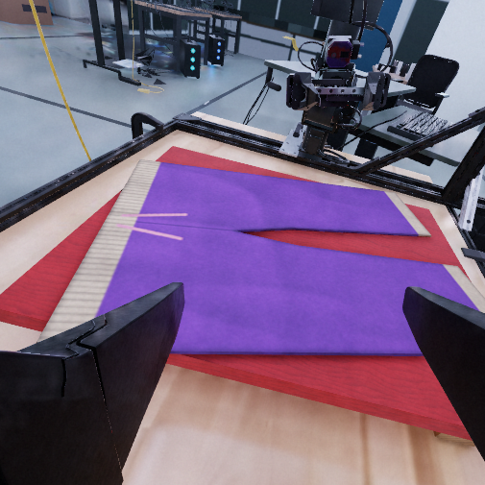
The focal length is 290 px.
Of the board near [340, 386] and the surface at [303, 423], the fingers are closer to the board near [340, 386].
Of the surface at [135, 469] and the surface at [134, 193], the fingers are closer to the surface at [135, 469].
